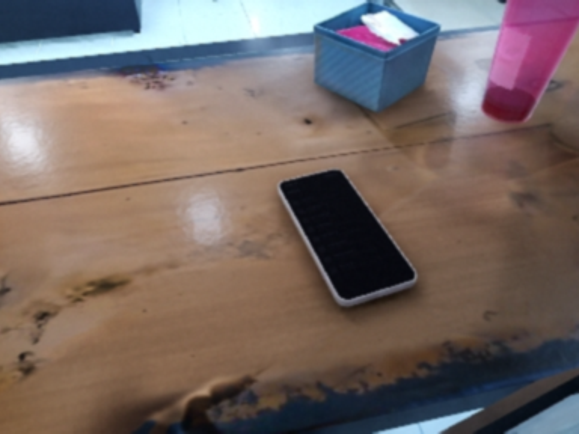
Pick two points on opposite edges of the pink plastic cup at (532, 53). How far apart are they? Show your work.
Physical size ≈ 7.6 cm
Edges: (497, 35), (557, 67)
Size in the image = √((557 − 497)² + (67 − 35)²) = 68 px
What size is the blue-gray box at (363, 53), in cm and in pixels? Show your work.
Physical size ≈ 16.2 cm
Edges: (313, 37), (426, 73)
Size in the image = √((426 − 313)² + (73 − 37)²) = 119 px
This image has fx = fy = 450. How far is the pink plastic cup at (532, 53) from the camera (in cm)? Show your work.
Distance from the camera = focal length × physical size ÷ size in the image = 450 × 7.6 ÷ 68 = 50.3 cm
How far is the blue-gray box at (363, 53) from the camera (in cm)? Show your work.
Distance from the camera = focal length × physical size ÷ size in the image = 450 × 16.2 ÷ 119 = 61.3 cm
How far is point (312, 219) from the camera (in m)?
0.434
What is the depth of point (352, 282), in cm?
37.9
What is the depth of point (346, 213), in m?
0.439
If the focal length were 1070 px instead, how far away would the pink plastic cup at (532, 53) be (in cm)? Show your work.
Distance from the camera = focal length × physical size ÷ size in the image = 1070 × 7.6 ÷ 68 = 119.6 cm
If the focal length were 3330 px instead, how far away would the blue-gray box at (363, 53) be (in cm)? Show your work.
Distance from the camera = focal length × physical size ÷ size in the image = 3330 × 16.2 ÷ 119 = 453.3 cm
